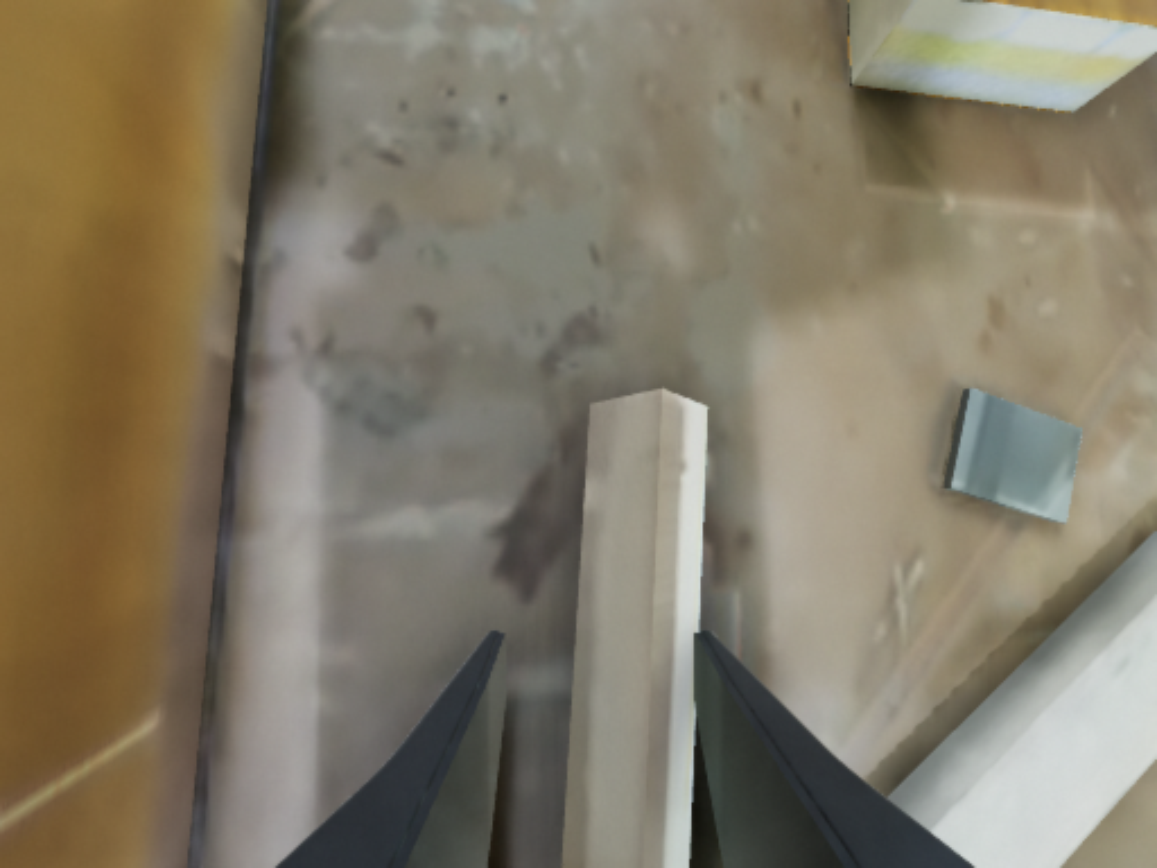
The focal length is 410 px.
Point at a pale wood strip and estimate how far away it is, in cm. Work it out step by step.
Pixel: (618, 645)
Edge pixels: (576, 626), (693, 633)
Size in the image = √((693 - 576)² + (633 - 626)²) = 117 px
True size ≈ 1.9 cm
Distance = focal length · true size / size in the image = 410 · 1.9 / 117 = 6.7 cm
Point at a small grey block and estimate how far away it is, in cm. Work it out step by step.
Pixel: (986, 432)
Edge pixels: (953, 436), (1075, 474)
Size in the image = √((1075 - 953)² + (474 - 436)²) = 128 px
True size ≈ 2.7 cm
Distance = focal length · true size / size in the image = 410 · 2.7 / 128 = 8.6 cm
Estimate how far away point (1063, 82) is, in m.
0.10
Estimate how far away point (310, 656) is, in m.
0.07
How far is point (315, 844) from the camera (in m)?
0.03
